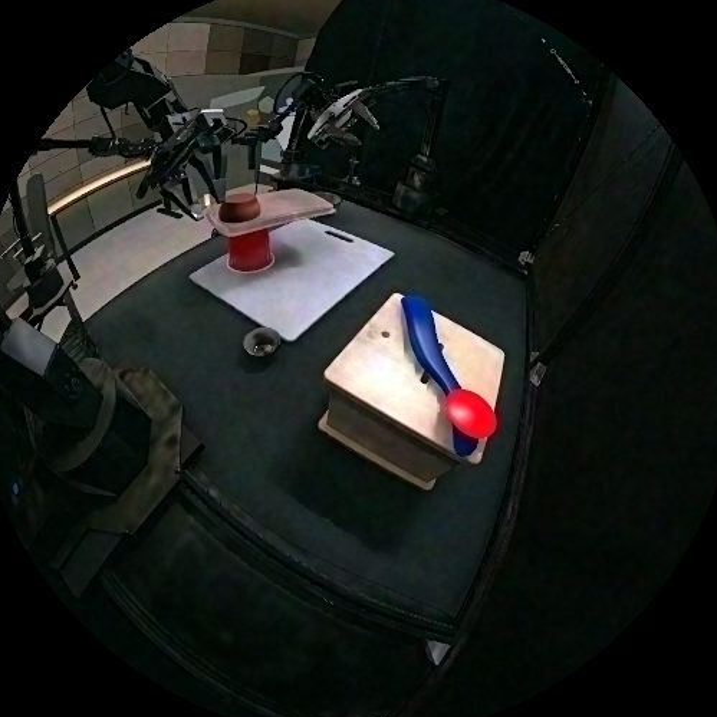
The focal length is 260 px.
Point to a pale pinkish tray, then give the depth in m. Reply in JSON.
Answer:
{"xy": [253, 242], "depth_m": 0.406}

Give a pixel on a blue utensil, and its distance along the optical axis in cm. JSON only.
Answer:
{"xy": [470, 408], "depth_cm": 19.3}

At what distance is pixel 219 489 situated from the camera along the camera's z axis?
0.23 meters

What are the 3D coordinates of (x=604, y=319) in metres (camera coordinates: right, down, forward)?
(0.339, -0.052, 0.250)

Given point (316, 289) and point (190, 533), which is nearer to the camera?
point (190, 533)

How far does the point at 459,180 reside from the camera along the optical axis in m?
0.75

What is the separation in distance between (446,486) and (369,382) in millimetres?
172

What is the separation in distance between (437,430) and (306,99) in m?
0.56

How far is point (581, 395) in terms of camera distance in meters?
0.25

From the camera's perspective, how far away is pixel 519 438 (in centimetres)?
32.5

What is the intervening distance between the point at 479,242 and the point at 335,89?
2.154 feet

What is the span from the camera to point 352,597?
0.566 ft

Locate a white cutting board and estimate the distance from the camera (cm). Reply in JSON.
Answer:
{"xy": [324, 273], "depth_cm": 47.4}

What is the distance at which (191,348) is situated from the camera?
0.33 metres

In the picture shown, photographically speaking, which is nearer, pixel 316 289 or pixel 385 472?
pixel 385 472

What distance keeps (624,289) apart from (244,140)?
39.64 inches

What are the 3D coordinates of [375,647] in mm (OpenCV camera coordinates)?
(18, 288, 149)

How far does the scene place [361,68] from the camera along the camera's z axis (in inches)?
22.01

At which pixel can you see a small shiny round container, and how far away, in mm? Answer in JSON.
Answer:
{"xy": [269, 339], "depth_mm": 356}

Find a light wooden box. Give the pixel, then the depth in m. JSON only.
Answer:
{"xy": [381, 374], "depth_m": 0.224}

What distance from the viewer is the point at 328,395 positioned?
32.6cm
